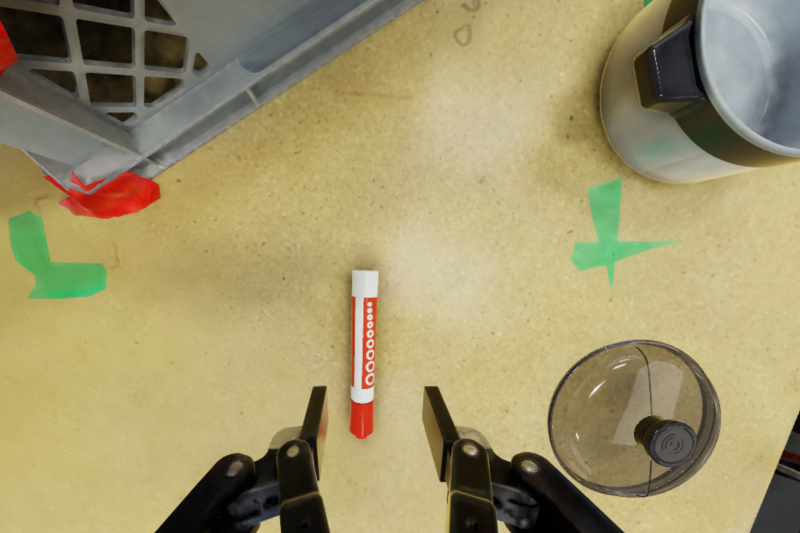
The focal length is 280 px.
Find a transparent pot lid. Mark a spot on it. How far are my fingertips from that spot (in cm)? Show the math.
Where the fingertips would meet: at (375, 399), depth ≈ 14.8 cm
Transparent pot lid: at (630, 387), depth ≈ 19.0 cm
Forward = object depth - fingertip depth = 19.0 - 14.8 = 4.2 cm
Right of the fingertips ≈ 17.7 cm
Down from the fingertips ≈ 0.9 cm
Total distance = √(forward² + right² + down²) = √(4.2² + 17.7² + 0.9²) = 18.2 cm
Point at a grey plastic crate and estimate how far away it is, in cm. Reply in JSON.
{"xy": [328, 1], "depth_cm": 16.1}
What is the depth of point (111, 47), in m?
0.182
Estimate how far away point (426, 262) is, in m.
0.199
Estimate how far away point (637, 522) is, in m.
0.222
